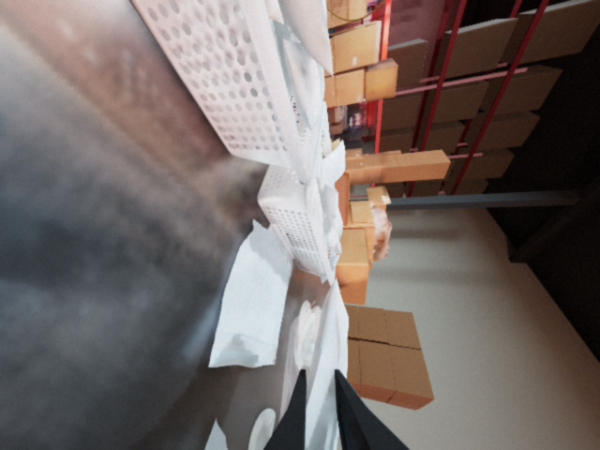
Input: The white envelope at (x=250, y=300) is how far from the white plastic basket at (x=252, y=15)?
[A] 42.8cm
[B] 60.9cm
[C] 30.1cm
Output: C
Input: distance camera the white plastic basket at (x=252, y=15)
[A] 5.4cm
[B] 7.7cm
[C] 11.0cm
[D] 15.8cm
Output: C
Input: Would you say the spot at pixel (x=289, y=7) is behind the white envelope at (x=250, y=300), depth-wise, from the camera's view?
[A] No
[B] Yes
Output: A
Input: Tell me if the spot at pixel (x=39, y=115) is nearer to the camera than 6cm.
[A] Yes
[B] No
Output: B
